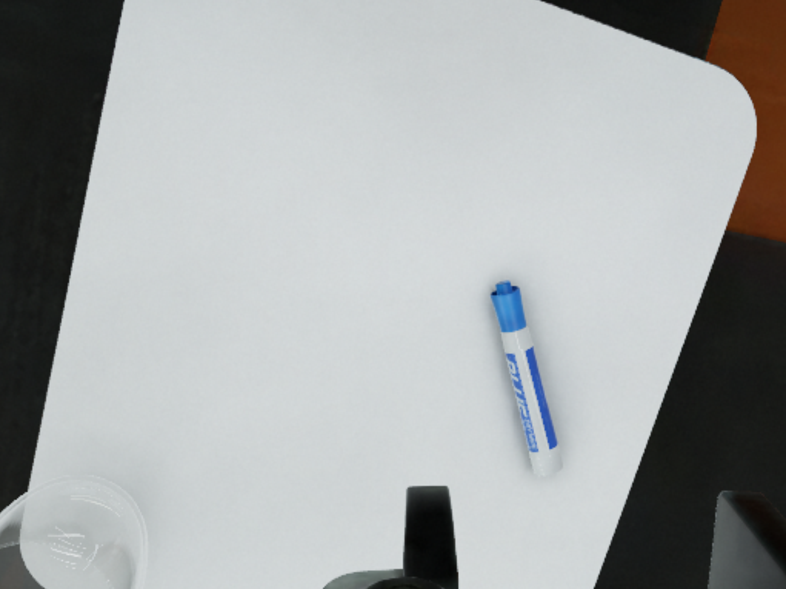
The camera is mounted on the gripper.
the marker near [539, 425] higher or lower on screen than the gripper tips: higher
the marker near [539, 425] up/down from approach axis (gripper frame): down 114 millimetres
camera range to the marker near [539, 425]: 574 millimetres
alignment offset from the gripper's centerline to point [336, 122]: left 68 millimetres, up 60 millimetres
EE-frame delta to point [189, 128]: left 147 millimetres, up 57 millimetres, forward 391 millimetres
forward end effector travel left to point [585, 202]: 410 millimetres
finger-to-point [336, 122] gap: 408 millimetres
